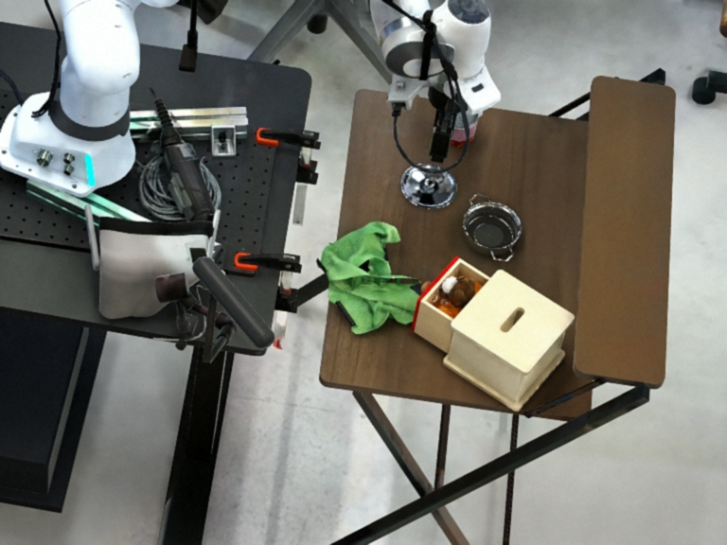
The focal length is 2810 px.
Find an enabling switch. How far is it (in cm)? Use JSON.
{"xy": [190, 177], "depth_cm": 462.0}
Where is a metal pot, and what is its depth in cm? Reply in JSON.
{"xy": [494, 223], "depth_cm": 479.5}
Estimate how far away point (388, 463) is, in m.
5.33
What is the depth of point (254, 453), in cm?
531.2
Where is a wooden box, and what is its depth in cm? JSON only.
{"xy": [494, 327], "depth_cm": 453.1}
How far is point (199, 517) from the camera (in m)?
5.19
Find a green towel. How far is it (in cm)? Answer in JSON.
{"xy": [373, 307], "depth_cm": 463.7}
